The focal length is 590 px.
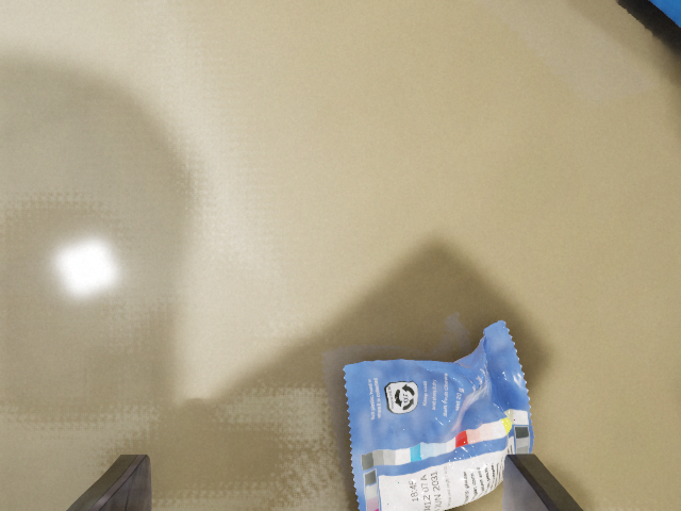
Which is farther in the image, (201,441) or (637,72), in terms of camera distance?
(637,72)

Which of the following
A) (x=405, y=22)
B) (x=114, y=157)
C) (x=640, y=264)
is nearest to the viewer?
(x=114, y=157)

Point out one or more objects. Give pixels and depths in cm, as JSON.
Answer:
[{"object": "blue packet", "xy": [400, 434], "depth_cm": 21.7}]

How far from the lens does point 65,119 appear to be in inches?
8.17

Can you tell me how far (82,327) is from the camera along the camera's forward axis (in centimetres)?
20.7

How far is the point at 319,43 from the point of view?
230 mm

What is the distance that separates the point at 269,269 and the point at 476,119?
10.5 cm

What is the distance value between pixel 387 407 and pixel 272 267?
6.7cm

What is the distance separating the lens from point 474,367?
0.726ft

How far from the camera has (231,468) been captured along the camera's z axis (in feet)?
0.72

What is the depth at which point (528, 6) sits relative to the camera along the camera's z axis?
0.25m

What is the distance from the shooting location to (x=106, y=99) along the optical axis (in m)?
0.21

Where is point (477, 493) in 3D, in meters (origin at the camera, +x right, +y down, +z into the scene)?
(0.051, 0.089, 0.221)

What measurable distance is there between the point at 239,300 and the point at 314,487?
0.08 metres

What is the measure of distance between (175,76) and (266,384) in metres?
0.12

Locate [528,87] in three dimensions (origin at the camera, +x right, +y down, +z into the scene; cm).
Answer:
(8.0, -7.1, 25.1)

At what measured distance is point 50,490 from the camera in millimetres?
204

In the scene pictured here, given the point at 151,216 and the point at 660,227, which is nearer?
the point at 151,216
